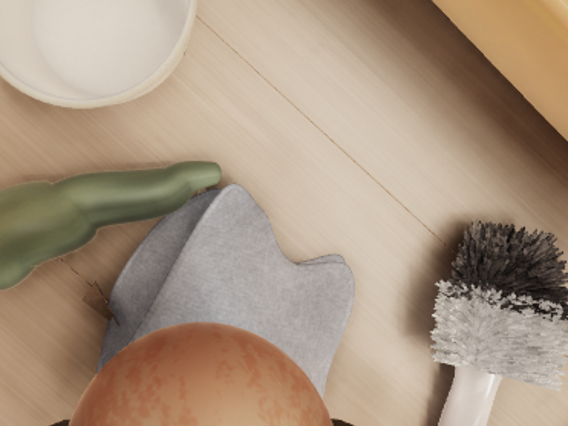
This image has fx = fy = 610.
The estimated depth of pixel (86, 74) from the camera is 308 millimeters.
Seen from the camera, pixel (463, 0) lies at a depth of 285 millimeters.
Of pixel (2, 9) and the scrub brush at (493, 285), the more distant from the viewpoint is the scrub brush at (493, 285).
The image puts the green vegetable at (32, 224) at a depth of 279 millimeters.
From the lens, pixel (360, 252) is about 342 millimeters away.
